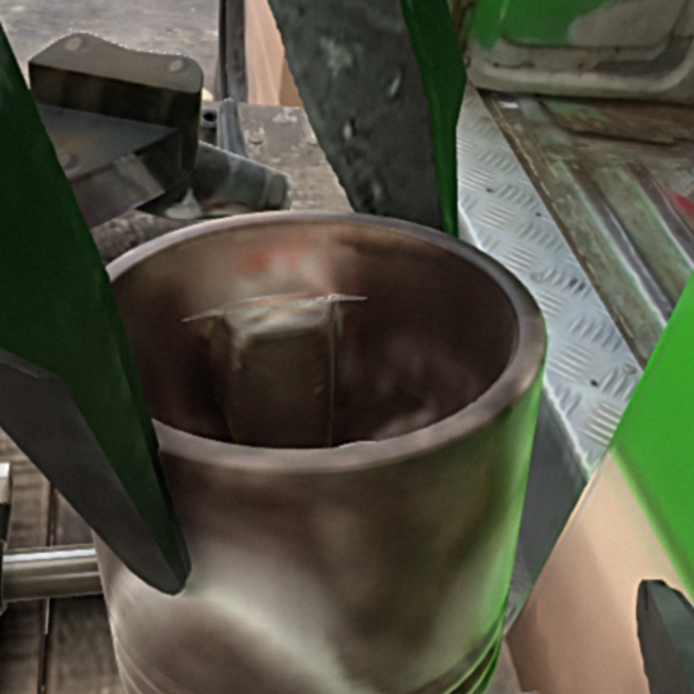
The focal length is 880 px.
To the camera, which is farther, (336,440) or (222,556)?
(336,440)

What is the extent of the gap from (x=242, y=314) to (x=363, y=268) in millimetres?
18

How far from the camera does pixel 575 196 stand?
29.37 inches

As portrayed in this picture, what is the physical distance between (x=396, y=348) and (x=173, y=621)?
5.3 centimetres

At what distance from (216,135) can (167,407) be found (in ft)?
1.16

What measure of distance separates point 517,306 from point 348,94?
0.04 metres

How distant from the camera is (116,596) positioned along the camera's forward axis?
105mm

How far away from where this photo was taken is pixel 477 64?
2.725 ft

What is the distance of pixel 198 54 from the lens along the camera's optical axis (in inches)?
71.76

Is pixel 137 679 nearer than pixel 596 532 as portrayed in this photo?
Yes

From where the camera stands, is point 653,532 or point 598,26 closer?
point 653,532

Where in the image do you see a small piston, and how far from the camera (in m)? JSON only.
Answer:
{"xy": [399, 543], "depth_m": 0.088}

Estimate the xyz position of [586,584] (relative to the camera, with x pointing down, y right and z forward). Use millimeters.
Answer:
(78, 79, 294)

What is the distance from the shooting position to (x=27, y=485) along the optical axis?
0.32 metres

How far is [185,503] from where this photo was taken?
0.280ft

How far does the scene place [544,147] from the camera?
0.79 metres

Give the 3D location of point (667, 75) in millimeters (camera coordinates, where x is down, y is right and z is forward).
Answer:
(-258, 304, 829)

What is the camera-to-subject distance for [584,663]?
29.7 centimetres
